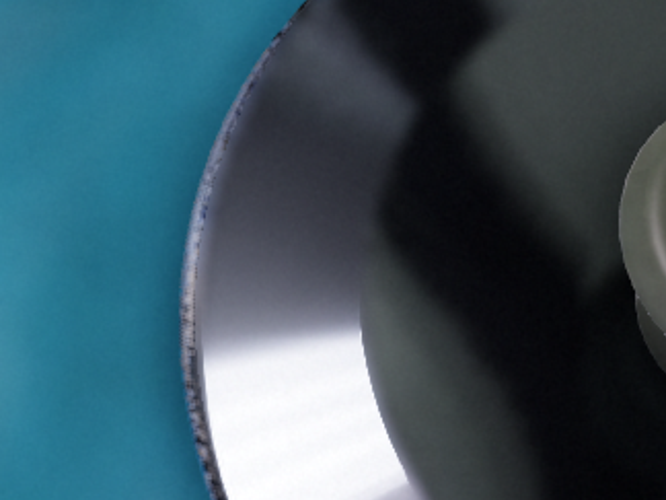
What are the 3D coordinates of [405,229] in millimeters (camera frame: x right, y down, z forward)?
(6, -2, 530)

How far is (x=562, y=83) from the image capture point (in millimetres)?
538

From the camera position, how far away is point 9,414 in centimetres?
53.7

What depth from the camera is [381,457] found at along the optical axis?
1.708 ft

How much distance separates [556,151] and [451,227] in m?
0.012

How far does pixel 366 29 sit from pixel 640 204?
0.139 ft

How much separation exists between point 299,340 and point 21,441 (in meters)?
0.028

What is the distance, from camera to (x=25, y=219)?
548 millimetres

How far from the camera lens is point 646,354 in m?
0.526

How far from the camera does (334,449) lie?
522 mm

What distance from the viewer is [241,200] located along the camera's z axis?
534 millimetres

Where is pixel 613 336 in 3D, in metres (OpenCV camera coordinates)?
(0.024, 0.007, 0.526)

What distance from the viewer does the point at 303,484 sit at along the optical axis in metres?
0.522

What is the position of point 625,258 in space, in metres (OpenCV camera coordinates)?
(0.025, 0.001, 0.511)

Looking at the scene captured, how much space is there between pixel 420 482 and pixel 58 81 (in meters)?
0.062

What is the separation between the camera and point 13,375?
0.539 meters
